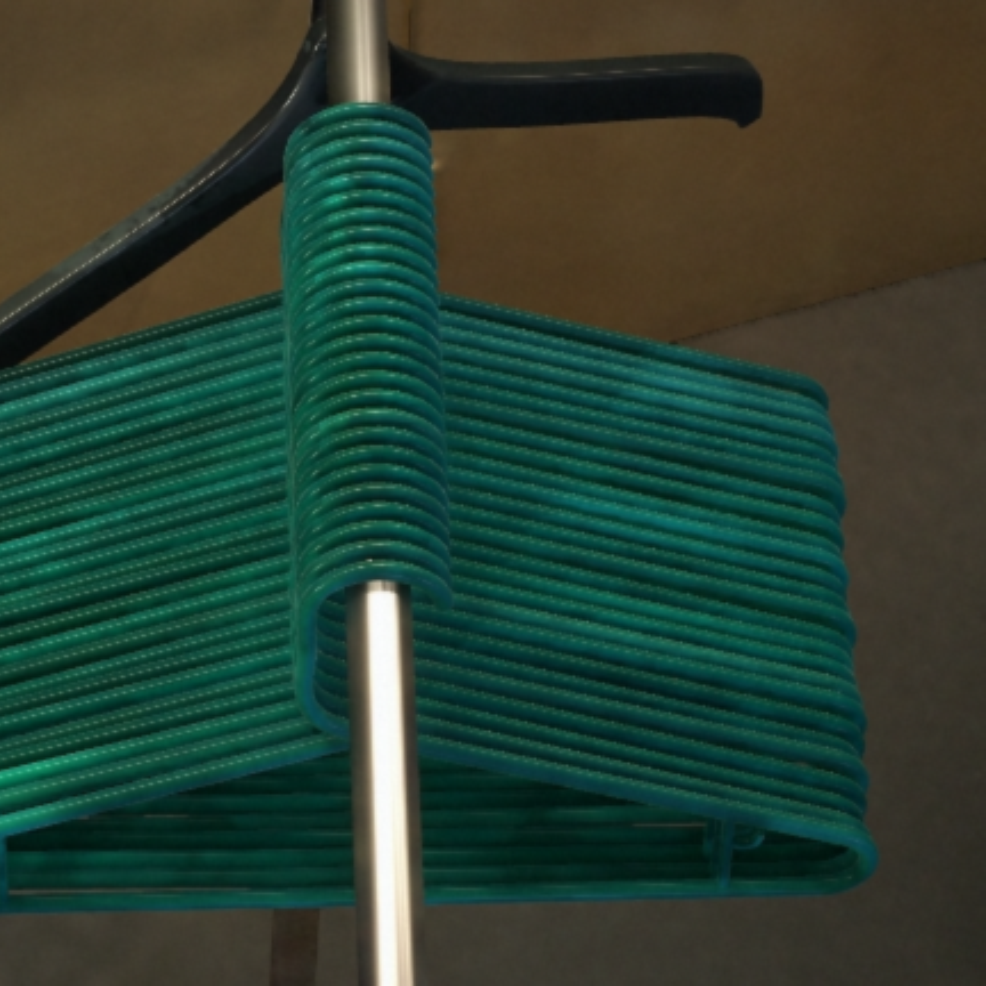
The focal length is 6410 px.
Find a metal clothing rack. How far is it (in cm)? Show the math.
Location: (382, 617)
Edge pixels: (351, 784), (419, 782)
Span in the image = √((419 - 351)² + (784 - 782)²) = 68 px
Real span ≈ 2.6 cm
Distance = focal length · real span / span in the image = 6410 · 2.6 / 68 = 245.1 cm
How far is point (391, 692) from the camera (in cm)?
243.1
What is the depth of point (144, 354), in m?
2.70
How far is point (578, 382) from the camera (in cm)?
269.9
